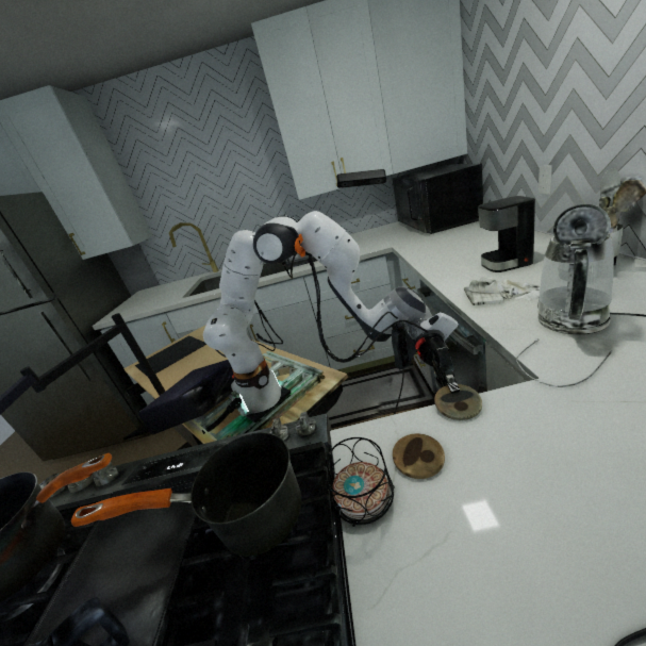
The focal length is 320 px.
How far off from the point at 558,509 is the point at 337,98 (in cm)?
211.7

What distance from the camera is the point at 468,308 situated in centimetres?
109.0

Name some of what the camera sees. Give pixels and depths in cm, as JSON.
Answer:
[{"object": "black stove grate", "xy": [288, 579], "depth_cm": 48.7}, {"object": "black pot", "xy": [257, 515], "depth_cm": 48.2}, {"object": "electric glass kettle", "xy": [577, 283], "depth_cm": 73.3}]

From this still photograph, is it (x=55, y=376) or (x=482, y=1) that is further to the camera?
(x=482, y=1)

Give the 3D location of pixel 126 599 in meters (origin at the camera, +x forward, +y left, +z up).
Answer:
(0.525, 0.315, -0.441)

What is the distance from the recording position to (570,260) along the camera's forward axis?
770mm

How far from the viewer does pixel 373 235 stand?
2292mm

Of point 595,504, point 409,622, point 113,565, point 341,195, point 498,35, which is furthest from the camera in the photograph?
point 341,195

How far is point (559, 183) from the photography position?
1.35 meters

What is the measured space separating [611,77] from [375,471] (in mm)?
1425

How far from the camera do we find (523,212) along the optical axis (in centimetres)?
115.7

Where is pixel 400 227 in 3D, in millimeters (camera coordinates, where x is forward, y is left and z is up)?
(2308, -563, 700)

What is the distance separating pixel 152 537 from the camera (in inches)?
24.01

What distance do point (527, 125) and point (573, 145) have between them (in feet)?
0.98

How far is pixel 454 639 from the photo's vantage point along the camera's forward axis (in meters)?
0.41

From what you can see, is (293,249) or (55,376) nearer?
(293,249)

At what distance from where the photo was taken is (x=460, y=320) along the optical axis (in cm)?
120.3

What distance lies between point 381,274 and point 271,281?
2.271ft
